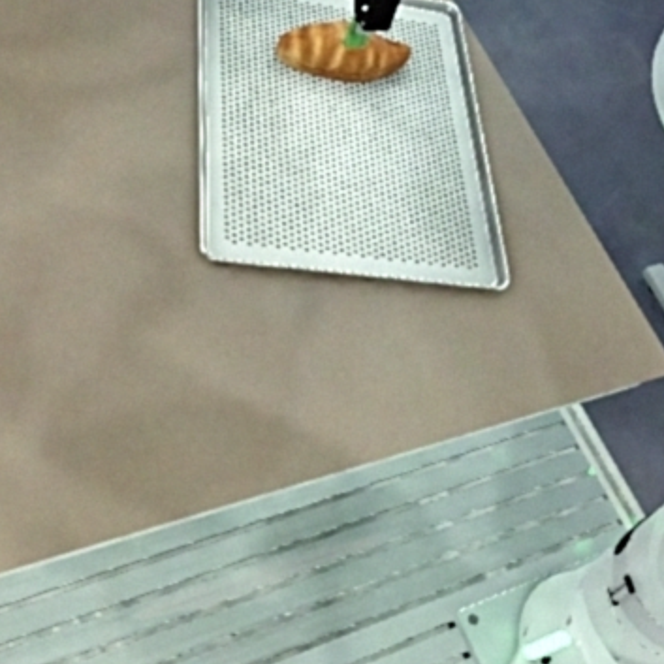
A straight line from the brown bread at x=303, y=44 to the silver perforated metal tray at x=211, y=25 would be 10 cm long.
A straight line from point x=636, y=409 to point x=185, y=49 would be 137 cm long.
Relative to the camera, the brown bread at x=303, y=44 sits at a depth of 122 cm.
